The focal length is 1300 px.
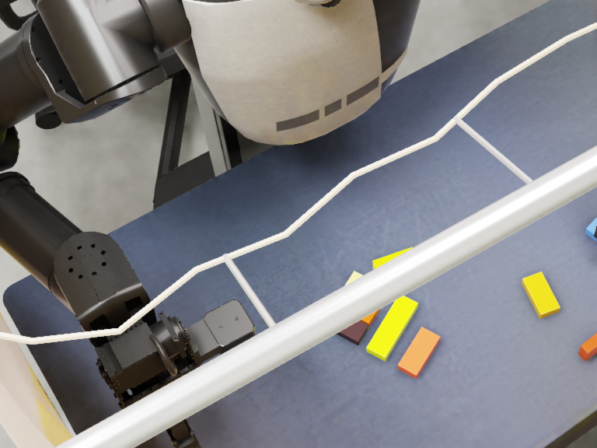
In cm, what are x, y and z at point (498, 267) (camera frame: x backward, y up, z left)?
(-176.3, -5.8, -27.1)

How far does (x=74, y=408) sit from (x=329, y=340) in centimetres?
34.7

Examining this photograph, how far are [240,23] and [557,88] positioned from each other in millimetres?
738

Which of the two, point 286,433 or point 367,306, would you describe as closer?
point 367,306

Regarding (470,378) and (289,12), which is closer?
(289,12)

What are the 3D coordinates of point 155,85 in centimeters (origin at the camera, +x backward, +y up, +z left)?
(-130.1, 13.9, 14.3)

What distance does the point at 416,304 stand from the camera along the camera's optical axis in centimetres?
173.0

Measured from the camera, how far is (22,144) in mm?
2799

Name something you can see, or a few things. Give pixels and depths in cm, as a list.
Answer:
- long yellow block [383,347]: 170.4 cm
- golden yellow block [543,292]: 172.5 cm

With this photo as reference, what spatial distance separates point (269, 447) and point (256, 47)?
57.5 cm

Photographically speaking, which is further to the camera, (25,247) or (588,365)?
(588,365)

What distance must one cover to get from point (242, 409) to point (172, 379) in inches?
10.04

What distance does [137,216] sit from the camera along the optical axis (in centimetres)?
269.4

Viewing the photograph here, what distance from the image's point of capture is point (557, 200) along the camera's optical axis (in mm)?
690

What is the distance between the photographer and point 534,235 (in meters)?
1.78

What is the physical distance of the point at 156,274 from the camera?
1.79 m

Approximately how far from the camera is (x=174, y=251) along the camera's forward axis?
1.81 metres

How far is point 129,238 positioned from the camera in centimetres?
182.4
